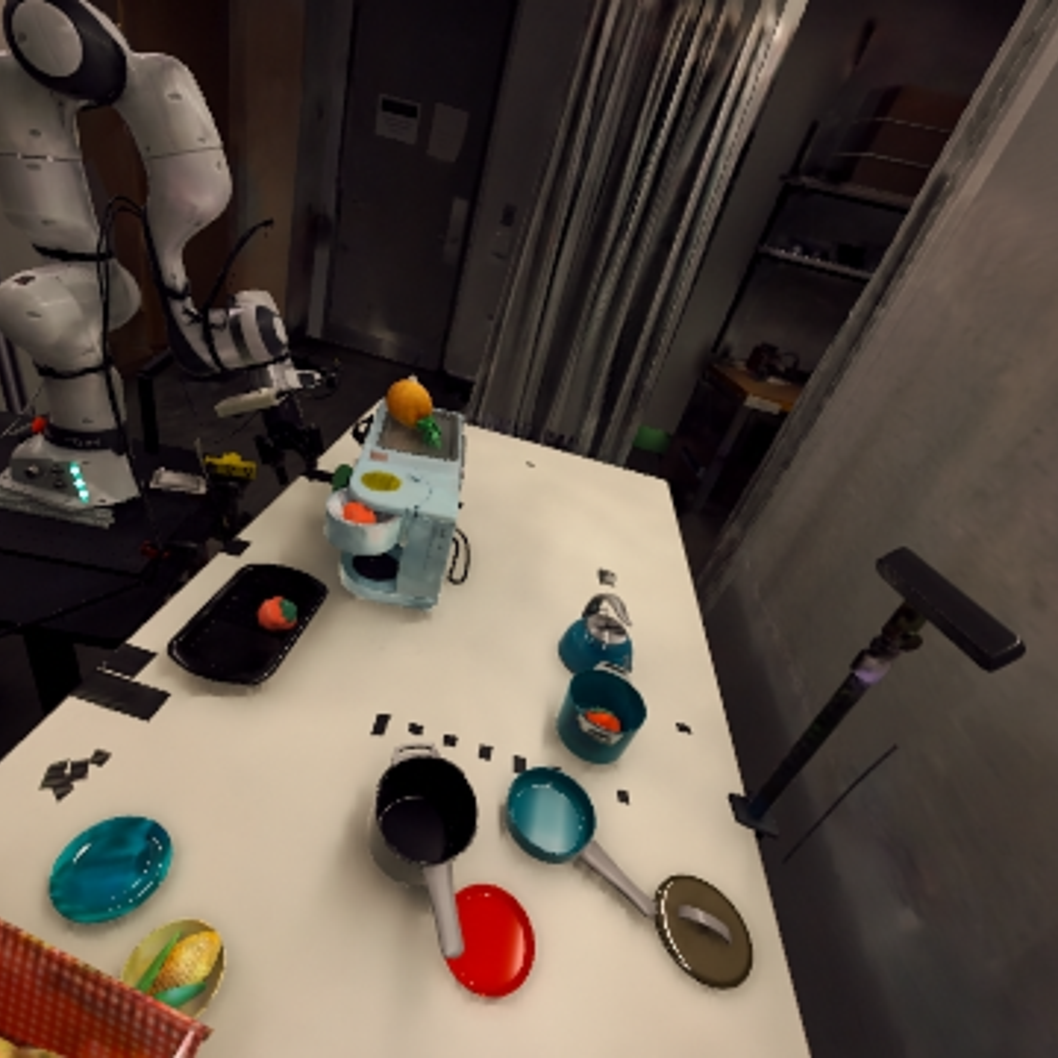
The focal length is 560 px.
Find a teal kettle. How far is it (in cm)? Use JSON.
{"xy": [586, 645], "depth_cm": 91.9}
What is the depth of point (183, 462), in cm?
129.8
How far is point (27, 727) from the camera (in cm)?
144.7
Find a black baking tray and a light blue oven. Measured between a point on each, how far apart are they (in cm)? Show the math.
Black baking tray: at (227, 645), depth ~ 83.1 cm
Light blue oven: at (398, 483), depth ~ 91.8 cm
Difference in the image plane ~ 34.3 cm
Depth difference = 91.8 - 83.1 = 8.7 cm
Straight-line distance = sqrt(difference in the image plane**2 + depth difference**2) = sqrt(34.3**2 + 8.7**2) = 35.4 cm
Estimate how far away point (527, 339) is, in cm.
264.9
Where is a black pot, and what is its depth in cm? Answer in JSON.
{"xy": [424, 836], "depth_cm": 65.6}
